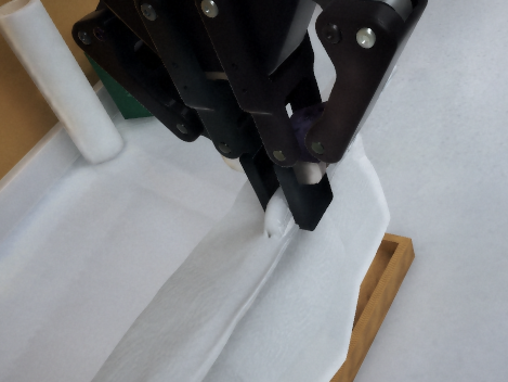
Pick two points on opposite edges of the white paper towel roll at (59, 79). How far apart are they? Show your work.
Actual size ≈ 5.7 cm
Edges: (41, 92), (80, 66)
Size in the image = sqrt((80 - 41)^2 + (92 - 66)^2) = 47 px
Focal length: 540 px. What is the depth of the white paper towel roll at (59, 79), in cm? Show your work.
Depth = focal length * actual size / size in the image = 540 * 5.7 / 47 = 65.5 cm
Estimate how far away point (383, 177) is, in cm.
57.1
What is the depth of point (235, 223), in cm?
24.1
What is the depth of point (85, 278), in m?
0.576
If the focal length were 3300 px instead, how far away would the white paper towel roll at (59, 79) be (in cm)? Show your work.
Depth = focal length * actual size / size in the image = 3300 * 5.7 / 47 = 400.2 cm
